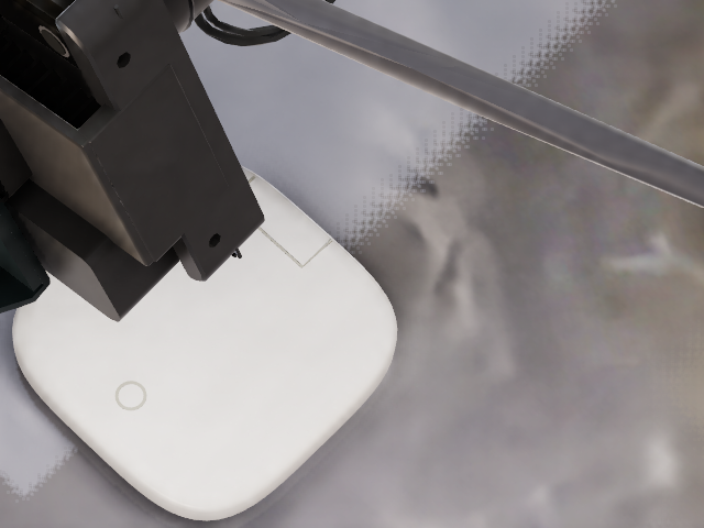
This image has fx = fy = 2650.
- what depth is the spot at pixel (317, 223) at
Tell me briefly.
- Depth: 22.7 in.
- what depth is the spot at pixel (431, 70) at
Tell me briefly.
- Depth: 11.7 in.
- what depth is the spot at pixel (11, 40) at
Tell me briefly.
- Depth: 15.9 in.
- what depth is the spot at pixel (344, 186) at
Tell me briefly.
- Depth: 22.9 in.
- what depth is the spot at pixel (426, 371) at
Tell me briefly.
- Depth: 22.3 in.
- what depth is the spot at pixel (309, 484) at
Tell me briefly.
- Depth: 21.8 in.
